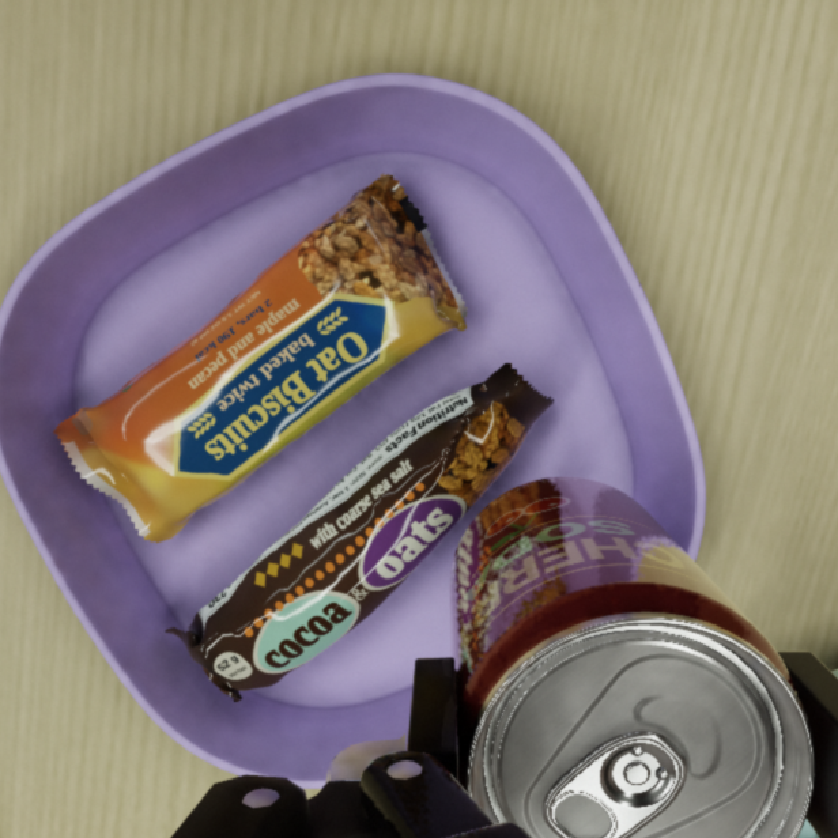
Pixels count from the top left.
Distance of the snack bar near (433, 490) from the lens? Answer in centimetres.
24.5 centimetres
How wide is the snack bar near (433, 490), for grasping purposes? Answer in centimetres.
3.3 centimetres
how long is the orange granola bar near (195, 418) actually, not in the image
Answer in centimetres.
12.1 centimetres
Give me a length estimate for the snack bar near (433, 490). Answer in centimetres.
12.6 centimetres
Where along the depth axis is the orange granola bar near (195, 418), counting from the camera? Answer in centimetres.
25.0 centimetres
Not the length, the width: how wide is the orange granola bar near (195, 418)? Answer in centimetres.
4.1 centimetres
